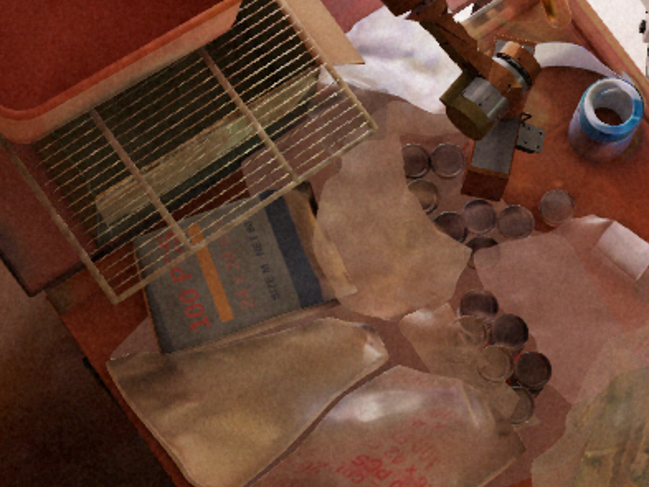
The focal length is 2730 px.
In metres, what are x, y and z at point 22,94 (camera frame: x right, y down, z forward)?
(-0.314, -0.154, 2.828)

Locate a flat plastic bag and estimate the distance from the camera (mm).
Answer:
(575,309), 2972 mm

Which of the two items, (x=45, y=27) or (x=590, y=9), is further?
(x=590, y=9)

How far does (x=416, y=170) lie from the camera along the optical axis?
300.9 centimetres

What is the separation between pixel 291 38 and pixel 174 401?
0.408 metres

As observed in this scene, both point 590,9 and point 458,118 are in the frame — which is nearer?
point 458,118

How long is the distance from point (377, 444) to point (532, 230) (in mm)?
315

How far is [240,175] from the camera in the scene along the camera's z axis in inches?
118.54

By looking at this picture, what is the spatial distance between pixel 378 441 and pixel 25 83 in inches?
20.71

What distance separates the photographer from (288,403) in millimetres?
2908

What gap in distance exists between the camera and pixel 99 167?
302.4cm

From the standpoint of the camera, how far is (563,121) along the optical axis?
120.51 inches

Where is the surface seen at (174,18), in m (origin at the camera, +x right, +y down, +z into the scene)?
(-0.158, -0.236, 2.864)

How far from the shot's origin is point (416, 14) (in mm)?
2677

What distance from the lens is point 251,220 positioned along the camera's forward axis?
294.7 cm

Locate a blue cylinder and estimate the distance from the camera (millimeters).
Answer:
(628,104), 3020 millimeters

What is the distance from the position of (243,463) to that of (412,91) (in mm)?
455

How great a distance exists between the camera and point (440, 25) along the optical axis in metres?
2.687
